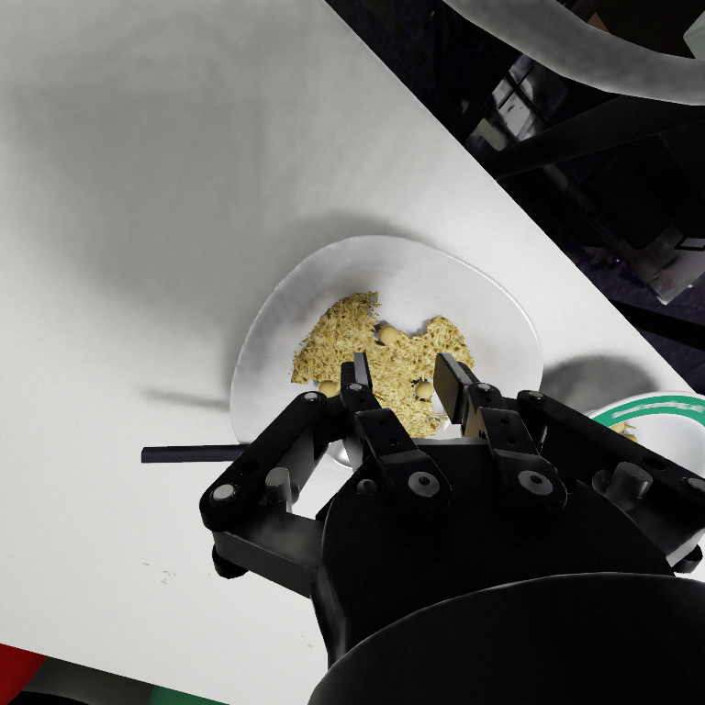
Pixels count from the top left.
By what amount is the rice @ x=412, y=420 deeper than the spoon @ x=156, y=455? -> about 0.057 m
How far from the camera would you say pixel x=637, y=572 is? -> about 0.058 m
How far does the camera sit from pixel x=258, y=589? -> about 0.362 m
I'd like the distance from the camera to pixel x=461, y=349. -> about 0.233 m
